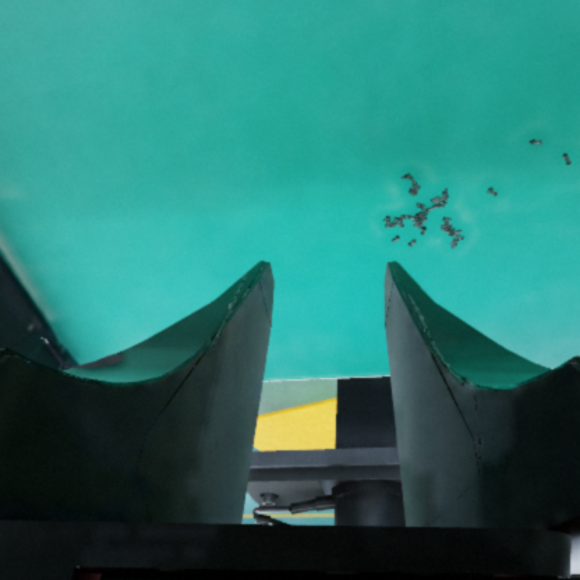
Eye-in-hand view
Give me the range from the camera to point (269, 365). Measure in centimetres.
32.2 centimetres
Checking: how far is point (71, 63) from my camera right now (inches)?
6.9 inches
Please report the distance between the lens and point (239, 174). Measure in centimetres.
20.5 centimetres
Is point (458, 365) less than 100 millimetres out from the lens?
Yes
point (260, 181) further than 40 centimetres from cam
No
